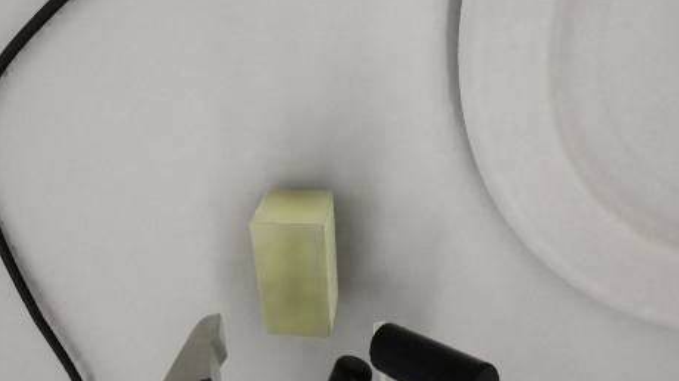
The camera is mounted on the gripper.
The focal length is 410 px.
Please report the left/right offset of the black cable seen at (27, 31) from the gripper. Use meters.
left 0.080 m
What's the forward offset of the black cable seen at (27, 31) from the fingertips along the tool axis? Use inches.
approx. 1.7 in
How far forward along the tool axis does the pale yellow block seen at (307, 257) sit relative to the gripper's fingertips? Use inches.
approx. 0.4 in
